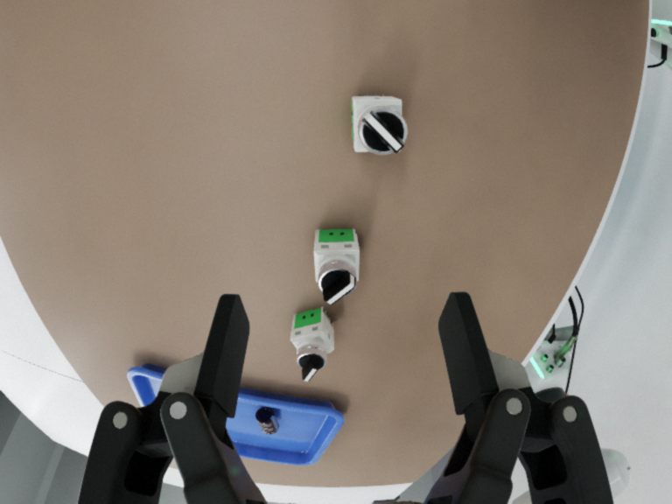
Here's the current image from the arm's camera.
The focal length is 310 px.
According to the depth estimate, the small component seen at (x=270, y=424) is 41.0 cm from the camera.
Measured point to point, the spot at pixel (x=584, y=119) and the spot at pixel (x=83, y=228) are 51.6 cm apart.
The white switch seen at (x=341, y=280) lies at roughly 21.5 cm from the camera.
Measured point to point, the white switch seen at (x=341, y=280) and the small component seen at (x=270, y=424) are 32.5 cm apart.
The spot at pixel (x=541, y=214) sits 25.9 cm from the camera.
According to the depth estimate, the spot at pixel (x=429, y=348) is 35.8 cm from the camera.
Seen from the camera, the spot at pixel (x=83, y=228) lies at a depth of 25.8 cm.
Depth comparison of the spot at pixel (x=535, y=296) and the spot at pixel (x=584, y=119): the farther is the spot at pixel (x=535, y=296).
